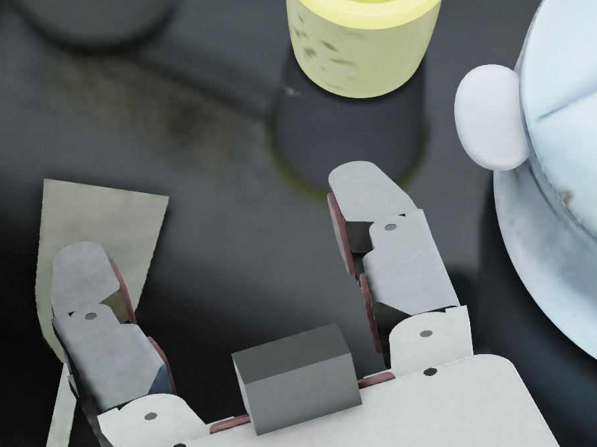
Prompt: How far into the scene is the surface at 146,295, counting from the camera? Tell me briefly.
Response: 137 centimetres.

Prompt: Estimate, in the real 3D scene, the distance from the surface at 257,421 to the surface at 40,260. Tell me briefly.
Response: ~30 centimetres

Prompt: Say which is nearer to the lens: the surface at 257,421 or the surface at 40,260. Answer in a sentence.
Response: The surface at 257,421 is nearer.

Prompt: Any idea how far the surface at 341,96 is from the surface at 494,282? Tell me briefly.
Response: Close to 12 centimetres.

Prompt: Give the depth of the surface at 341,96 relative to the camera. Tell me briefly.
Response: Close to 142 centimetres.

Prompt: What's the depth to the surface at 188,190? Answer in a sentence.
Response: Its depth is about 139 centimetres.

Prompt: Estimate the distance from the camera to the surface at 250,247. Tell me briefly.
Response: Around 138 centimetres.

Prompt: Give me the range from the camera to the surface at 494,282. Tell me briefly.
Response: About 138 centimetres from the camera.

